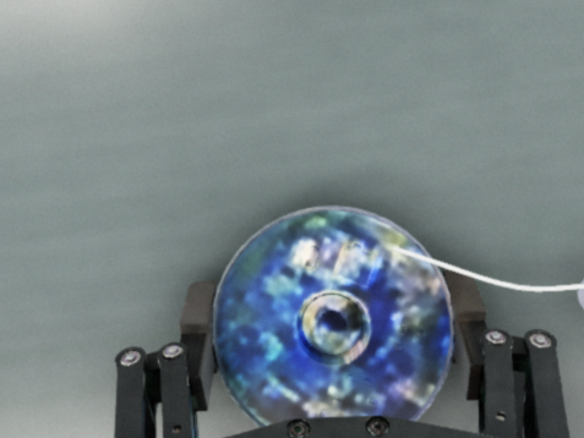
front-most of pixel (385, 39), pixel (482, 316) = pixel (482, 316)
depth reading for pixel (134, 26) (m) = 0.194
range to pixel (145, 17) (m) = 0.194
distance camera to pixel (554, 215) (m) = 0.187
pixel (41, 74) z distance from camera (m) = 0.195
